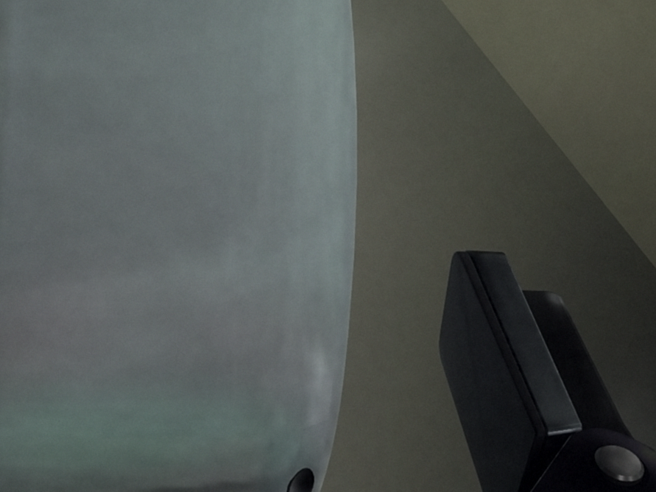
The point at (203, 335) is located 3 centimeters from the end effector's fingertips.
